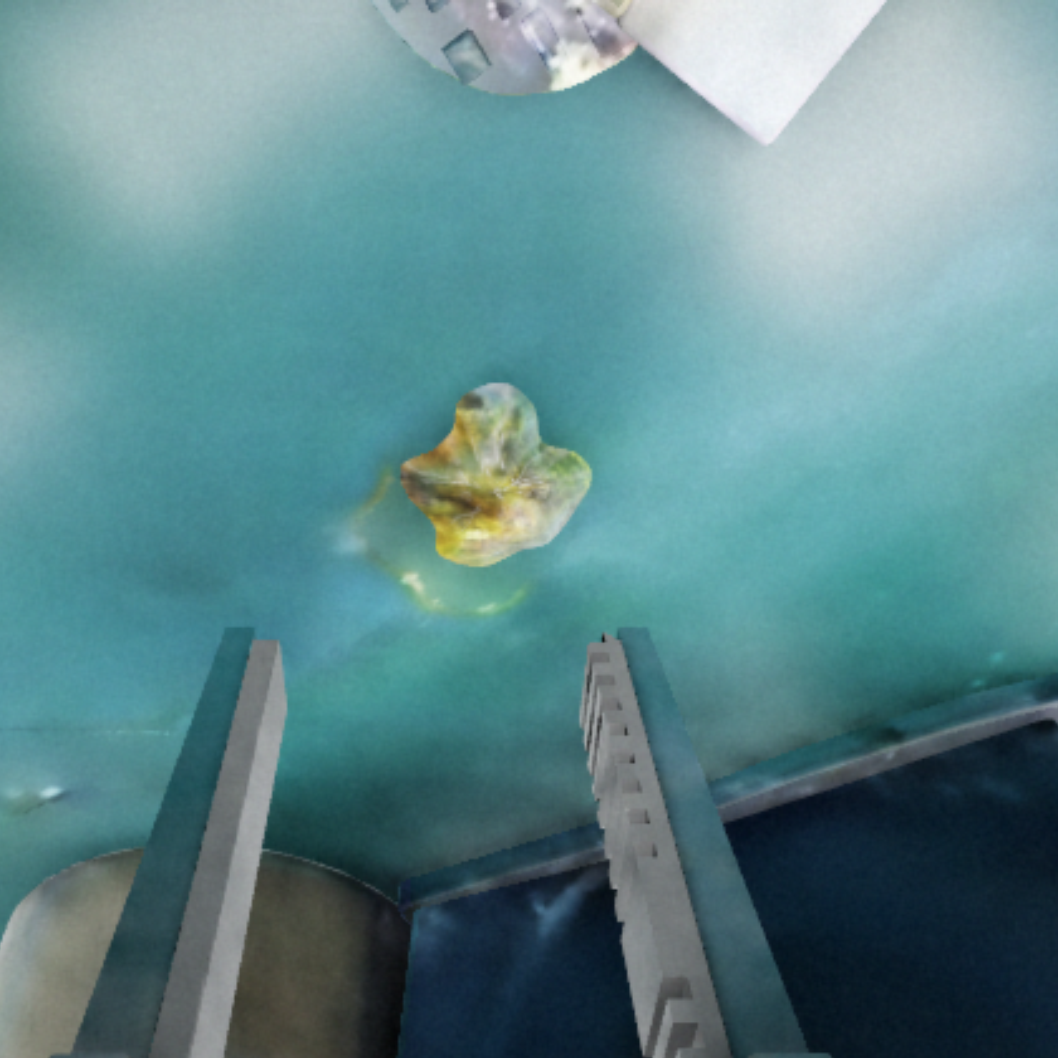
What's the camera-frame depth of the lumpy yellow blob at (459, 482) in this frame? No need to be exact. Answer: about 12 centimetres
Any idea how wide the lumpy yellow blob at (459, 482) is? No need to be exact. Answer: about 2 centimetres
